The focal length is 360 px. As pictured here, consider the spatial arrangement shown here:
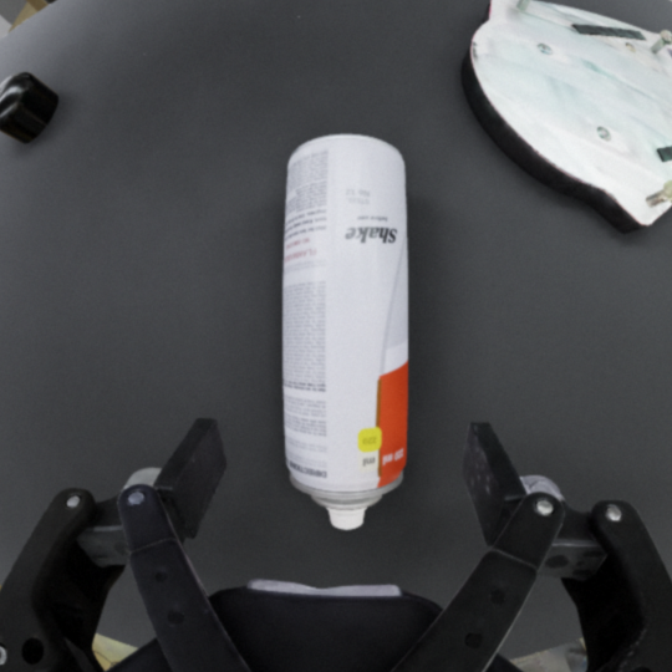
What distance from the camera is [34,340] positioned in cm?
19.1

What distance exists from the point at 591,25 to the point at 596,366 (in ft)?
0.843

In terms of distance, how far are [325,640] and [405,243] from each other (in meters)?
0.133

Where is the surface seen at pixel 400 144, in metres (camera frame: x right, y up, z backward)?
(0.034, 0.106, -0.177)

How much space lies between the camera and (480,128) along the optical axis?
174mm

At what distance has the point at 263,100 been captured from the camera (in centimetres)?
18.2

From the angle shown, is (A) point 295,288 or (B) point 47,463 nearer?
(A) point 295,288

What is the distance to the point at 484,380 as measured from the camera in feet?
0.568

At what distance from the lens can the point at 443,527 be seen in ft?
0.570

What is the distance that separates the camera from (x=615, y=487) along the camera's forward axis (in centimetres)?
16.6

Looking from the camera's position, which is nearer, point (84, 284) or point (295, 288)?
point (295, 288)

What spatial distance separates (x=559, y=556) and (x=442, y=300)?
13.3 cm

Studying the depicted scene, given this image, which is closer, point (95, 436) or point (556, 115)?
point (556, 115)

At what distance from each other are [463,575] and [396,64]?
31.8cm

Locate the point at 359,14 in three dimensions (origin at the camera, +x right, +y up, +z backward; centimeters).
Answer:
(1.1, 22.5, -17.9)

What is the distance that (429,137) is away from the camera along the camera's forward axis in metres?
0.176

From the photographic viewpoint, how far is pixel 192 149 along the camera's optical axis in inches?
7.26
